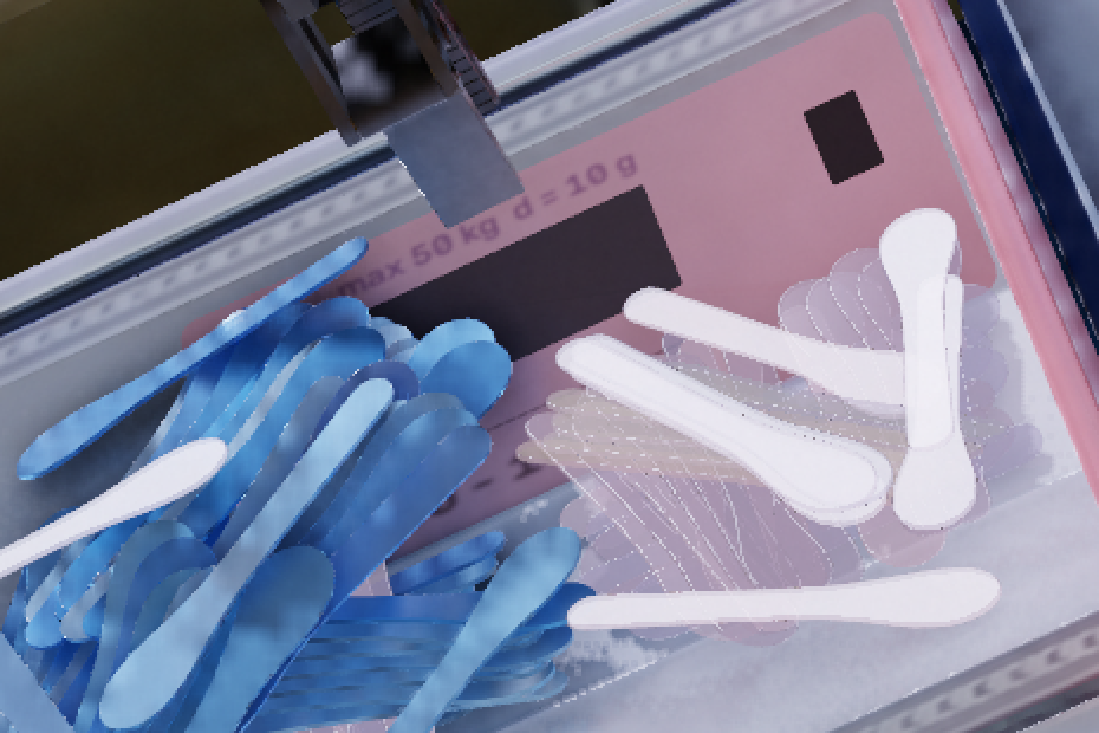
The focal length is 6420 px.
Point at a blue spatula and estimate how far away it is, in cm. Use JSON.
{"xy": [152, 689], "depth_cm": 167.2}
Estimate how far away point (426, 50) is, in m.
1.629
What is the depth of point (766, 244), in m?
1.785
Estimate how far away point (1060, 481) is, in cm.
169.1
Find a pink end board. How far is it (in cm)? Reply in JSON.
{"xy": [918, 1], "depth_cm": 174.6}
